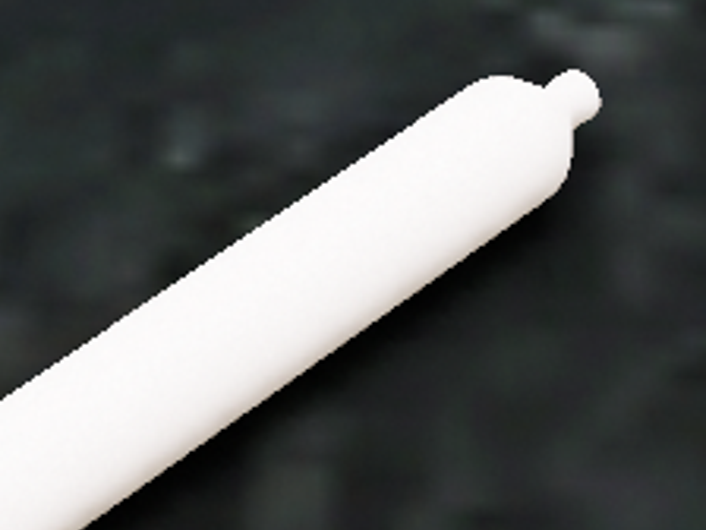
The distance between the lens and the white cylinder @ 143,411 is 22.9 cm.
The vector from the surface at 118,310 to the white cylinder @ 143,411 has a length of 2.2 cm.
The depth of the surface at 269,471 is 23.9 cm.
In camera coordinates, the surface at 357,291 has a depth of 24.0 cm.
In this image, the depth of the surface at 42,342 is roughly 24.6 cm.
